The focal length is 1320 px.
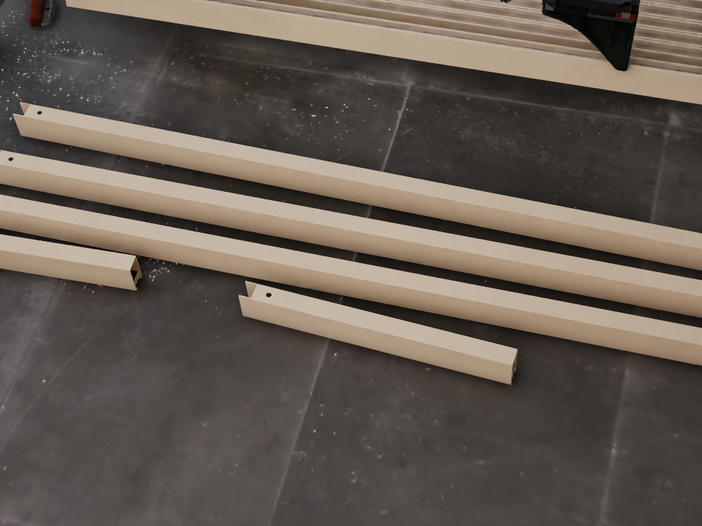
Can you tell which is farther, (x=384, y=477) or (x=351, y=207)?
(x=351, y=207)

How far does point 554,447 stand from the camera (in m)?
1.249

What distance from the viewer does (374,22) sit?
5.014 ft

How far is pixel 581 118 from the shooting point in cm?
149.0

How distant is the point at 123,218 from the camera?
1.393 m

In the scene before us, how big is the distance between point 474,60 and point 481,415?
44.2 centimetres

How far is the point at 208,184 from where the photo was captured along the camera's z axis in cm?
146.4

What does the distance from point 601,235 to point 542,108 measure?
211 mm

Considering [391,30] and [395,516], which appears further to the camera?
[391,30]

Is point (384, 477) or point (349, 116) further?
point (349, 116)

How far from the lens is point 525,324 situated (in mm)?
1316

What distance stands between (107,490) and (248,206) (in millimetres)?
334

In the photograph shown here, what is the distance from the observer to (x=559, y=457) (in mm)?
1242

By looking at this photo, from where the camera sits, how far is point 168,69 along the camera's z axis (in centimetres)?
157.3

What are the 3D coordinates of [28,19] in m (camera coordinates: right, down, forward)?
(-0.400, -0.302, 1.638)

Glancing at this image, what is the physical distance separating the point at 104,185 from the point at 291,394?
0.323 meters

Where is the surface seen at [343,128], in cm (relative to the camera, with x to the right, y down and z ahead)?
(-0.9, -15.3, 150.2)
